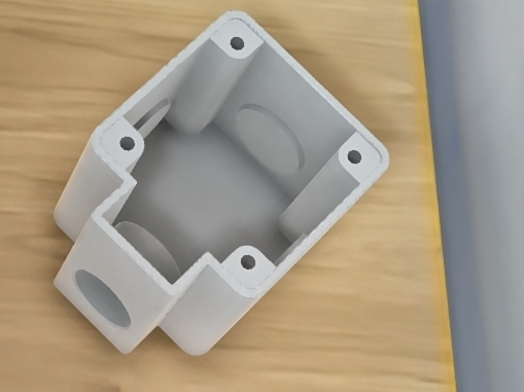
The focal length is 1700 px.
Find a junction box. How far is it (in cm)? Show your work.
Pixel: (168, 209)
Edge pixels: (80, 311), (313, 77)
Size in the image = √((313 - 80)² + (311 - 77)²) = 330 px
Physical size ≈ 8.4 cm
Depth = focal length · physical size / size in the image = 1700 · 8.4 / 330 = 43.3 cm
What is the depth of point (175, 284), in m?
0.396
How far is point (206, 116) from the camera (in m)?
0.455
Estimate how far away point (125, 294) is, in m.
0.415
